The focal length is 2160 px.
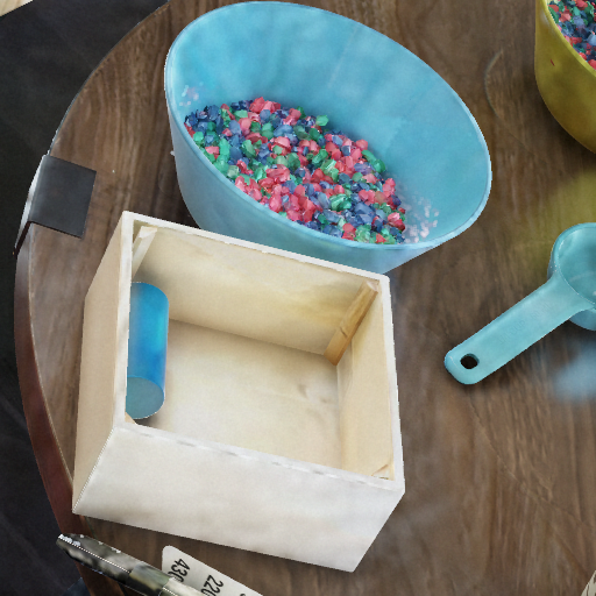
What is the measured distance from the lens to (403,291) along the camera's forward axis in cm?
111.8

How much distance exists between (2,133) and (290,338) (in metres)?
1.65

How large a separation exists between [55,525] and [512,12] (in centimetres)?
108.6

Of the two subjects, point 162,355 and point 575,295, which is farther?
point 575,295

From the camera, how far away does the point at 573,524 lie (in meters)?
1.05

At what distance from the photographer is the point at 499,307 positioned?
1.14m

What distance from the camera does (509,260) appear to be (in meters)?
1.17

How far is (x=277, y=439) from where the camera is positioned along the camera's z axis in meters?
1.00

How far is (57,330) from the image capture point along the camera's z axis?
3.309ft

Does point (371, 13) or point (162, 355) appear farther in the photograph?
point (371, 13)

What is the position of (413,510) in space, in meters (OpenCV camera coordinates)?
(0.055, 0.100, 1.015)

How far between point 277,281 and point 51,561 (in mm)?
1264

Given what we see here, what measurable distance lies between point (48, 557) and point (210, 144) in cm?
118.9

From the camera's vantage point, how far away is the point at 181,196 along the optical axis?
1.10 m

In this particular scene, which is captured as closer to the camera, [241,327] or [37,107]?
[241,327]

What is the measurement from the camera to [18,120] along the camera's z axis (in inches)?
105.12

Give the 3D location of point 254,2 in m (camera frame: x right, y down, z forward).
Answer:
(-0.023, -0.154, 1.122)
